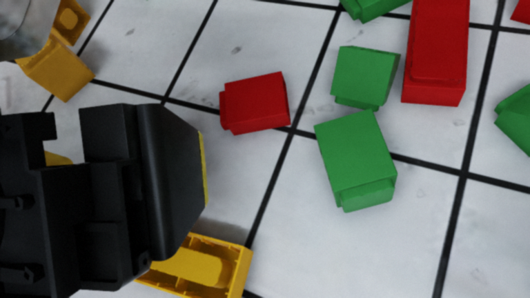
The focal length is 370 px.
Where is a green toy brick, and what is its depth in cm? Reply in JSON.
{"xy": [349, 167], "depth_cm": 18.5}
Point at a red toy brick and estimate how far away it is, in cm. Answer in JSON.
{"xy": [443, 66], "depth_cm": 20.3}
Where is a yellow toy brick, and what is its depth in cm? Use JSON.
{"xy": [65, 67], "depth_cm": 27.4}
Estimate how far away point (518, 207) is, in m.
0.189
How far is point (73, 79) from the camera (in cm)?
28.4
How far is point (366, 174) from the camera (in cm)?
18.1
